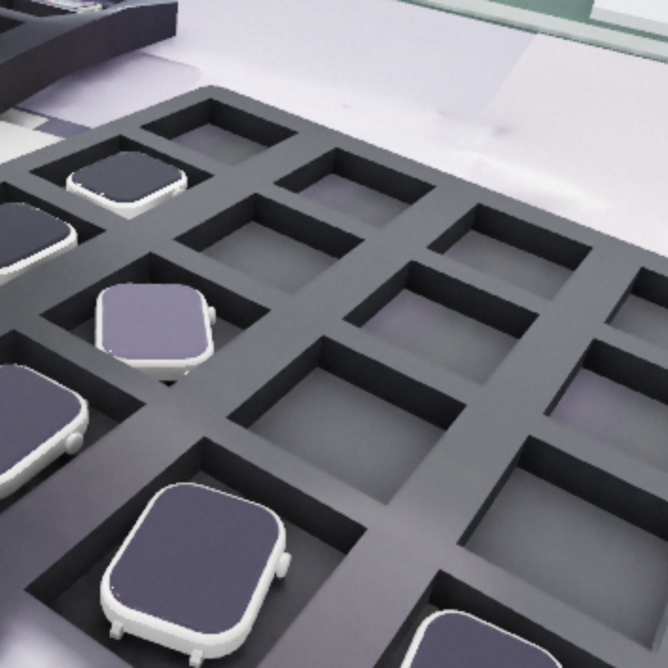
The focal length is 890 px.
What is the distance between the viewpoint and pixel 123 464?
23.4 centimetres

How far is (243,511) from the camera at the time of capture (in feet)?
0.751

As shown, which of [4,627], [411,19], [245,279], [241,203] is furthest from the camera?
[411,19]

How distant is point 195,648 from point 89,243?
6.56 inches

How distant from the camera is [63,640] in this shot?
18.9cm

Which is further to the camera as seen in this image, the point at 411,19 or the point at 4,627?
the point at 411,19

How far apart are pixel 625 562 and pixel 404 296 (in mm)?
135

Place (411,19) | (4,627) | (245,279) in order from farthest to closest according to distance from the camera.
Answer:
1. (411,19)
2. (245,279)
3. (4,627)

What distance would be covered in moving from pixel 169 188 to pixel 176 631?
8.35 inches

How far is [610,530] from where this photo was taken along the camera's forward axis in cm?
26.1

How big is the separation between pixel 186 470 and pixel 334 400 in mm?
62

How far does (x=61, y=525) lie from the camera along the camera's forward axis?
214 mm

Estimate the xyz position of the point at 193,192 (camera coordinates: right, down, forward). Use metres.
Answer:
(-0.057, -0.058, 0.361)

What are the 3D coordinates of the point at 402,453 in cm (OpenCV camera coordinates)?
(2.1, 3.7, 27.4)

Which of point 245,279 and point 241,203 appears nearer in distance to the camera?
point 245,279

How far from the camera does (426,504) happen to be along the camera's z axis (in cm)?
23.9

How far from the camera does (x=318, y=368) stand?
302 mm

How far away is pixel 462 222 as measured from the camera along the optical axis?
384 mm

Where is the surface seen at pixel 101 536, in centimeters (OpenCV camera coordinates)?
(-5.8, 5.0, 21.9)

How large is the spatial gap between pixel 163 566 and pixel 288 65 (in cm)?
49.0

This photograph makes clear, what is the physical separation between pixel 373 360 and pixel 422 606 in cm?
8.8

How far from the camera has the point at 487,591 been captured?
0.219m
